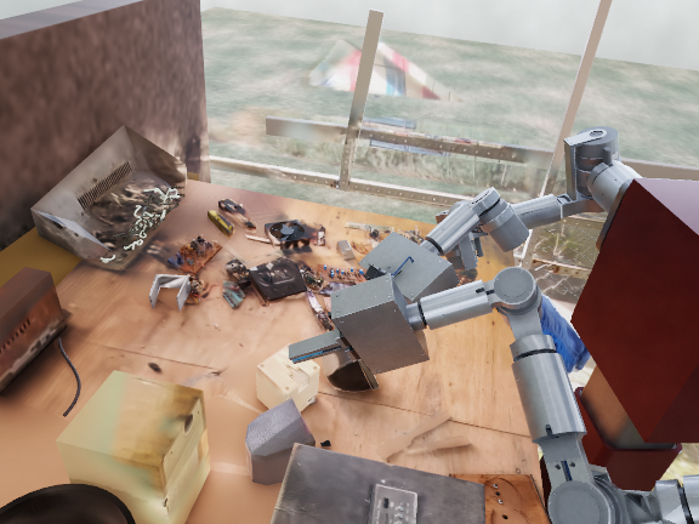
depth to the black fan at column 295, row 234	1.56 meters
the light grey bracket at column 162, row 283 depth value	1.31 meters
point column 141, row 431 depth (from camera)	0.73 meters
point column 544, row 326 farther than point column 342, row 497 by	0.77 meters
